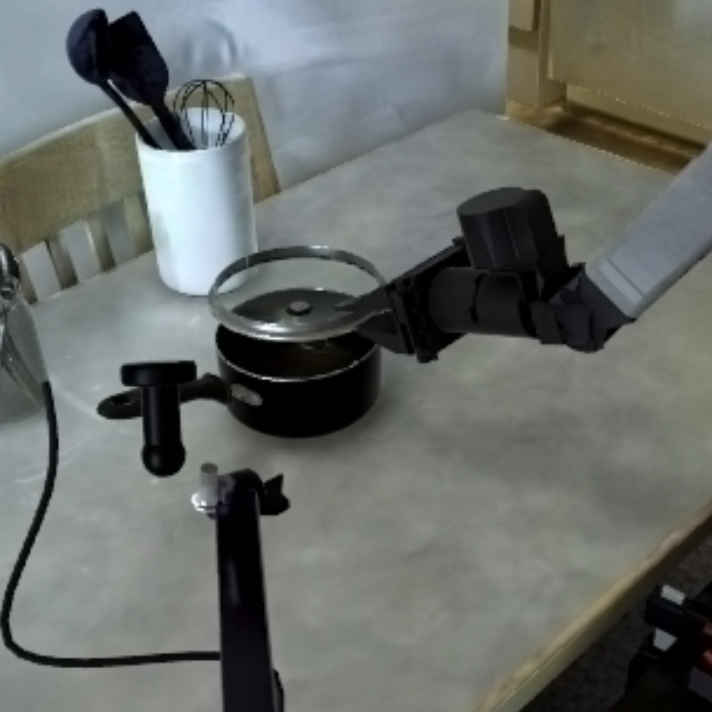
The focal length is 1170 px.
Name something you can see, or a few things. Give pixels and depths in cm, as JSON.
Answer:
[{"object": "black spatula", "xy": [134, 55], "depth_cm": 130.5}, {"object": "black ladle", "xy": [90, 29], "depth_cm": 121.0}, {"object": "lid", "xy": [312, 284], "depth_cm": 115.8}]

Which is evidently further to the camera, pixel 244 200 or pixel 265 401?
pixel 244 200

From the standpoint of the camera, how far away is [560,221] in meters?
1.472

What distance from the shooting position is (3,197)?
1.335 meters

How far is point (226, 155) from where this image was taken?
1.264m

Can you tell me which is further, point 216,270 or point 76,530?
point 216,270

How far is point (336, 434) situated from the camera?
3.730 ft

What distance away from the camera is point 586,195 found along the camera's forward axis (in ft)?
5.008

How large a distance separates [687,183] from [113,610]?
0.560m

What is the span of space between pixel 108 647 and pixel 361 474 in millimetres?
283

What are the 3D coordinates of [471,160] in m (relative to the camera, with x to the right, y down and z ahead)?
(0.161, -0.272, 1.627)

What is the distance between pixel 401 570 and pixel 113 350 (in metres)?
0.459

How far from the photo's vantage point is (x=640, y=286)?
33.77 inches

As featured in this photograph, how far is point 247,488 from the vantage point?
2.214ft

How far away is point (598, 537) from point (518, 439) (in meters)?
0.148

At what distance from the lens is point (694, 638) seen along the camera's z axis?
93.8 cm

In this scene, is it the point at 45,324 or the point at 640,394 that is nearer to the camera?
the point at 640,394

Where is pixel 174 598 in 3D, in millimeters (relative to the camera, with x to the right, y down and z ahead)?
(-150, 200, 968)
